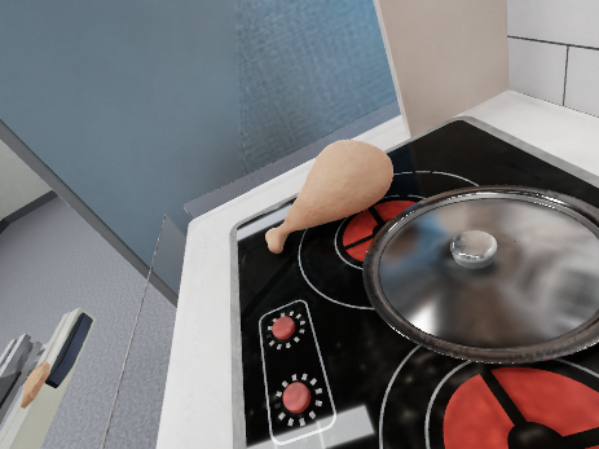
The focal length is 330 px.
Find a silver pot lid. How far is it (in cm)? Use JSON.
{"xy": [529, 300], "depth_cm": 12.2}
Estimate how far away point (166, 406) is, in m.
0.175
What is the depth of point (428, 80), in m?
0.228
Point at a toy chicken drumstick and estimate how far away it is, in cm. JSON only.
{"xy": [347, 174], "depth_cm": 18.2}
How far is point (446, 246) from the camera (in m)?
0.154
